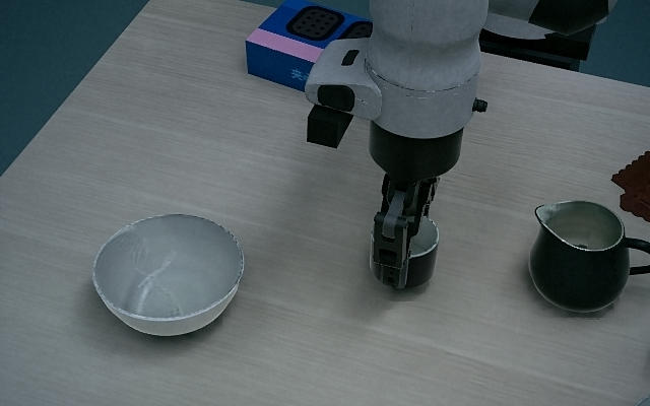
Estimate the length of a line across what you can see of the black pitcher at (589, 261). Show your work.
Actual size ≈ 9.7 cm
Edges: (589, 200), (589, 311)
Size in pixels = 311 - 200 = 111 px
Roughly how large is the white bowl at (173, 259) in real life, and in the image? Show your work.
Actual size ≈ 12.4 cm
Edges: (92, 275), (241, 275)
Size in pixels = 241 - 92 = 149 px
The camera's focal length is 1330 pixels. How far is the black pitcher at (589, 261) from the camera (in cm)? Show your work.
Depth = focal length × actual size / size in pixels = 1330 × 9.7 / 111 = 116.2 cm
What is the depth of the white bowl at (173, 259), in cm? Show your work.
Depth = focal length × actual size / size in pixels = 1330 × 12.4 / 149 = 110.7 cm
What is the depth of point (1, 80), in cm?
283.0
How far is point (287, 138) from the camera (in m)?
1.328
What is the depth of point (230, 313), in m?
1.149
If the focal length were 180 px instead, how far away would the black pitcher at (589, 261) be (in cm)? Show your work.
Depth = focal length × actual size / size in pixels = 180 × 9.7 / 111 = 15.7 cm
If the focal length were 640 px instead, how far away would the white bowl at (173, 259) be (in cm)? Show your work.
Depth = focal length × actual size / size in pixels = 640 × 12.4 / 149 = 53.3 cm
